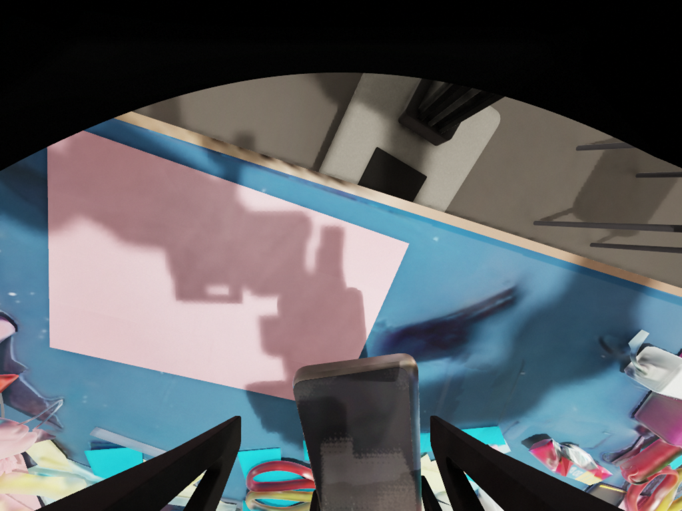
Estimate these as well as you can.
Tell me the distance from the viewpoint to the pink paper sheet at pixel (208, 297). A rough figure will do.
approximately 20 cm
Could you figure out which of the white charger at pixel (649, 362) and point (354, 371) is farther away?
the white charger at pixel (649, 362)
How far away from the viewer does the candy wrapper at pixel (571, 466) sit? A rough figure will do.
approximately 27 cm
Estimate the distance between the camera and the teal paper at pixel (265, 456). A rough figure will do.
approximately 26 cm
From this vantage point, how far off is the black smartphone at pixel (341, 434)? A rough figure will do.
approximately 14 cm
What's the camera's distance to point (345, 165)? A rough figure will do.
approximately 68 cm
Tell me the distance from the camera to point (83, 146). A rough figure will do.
approximately 16 cm
